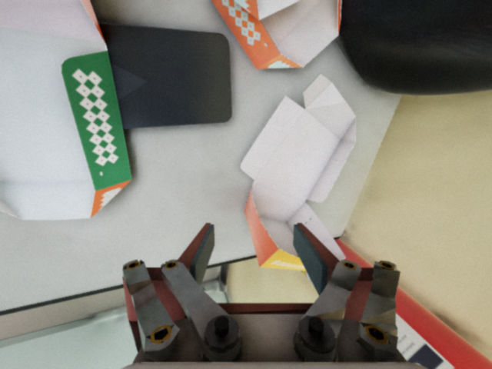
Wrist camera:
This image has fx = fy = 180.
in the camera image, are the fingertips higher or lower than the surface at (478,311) higher
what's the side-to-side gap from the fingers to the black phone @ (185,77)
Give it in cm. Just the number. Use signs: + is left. +6.0
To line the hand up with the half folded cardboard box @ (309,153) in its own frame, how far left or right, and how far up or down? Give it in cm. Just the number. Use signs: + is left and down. (-8.0, -7.0)
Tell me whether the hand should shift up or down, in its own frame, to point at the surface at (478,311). down
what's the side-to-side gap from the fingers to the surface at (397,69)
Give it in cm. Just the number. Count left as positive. -14.9
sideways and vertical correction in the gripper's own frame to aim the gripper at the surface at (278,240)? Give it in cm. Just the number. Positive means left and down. (-3.9, +4.9)
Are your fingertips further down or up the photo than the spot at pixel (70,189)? down
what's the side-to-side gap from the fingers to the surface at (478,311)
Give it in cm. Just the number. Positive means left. -31.8
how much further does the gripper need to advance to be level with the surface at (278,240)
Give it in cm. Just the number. 7.9
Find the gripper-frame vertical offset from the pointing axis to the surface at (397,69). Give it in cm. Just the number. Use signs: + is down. -15.5
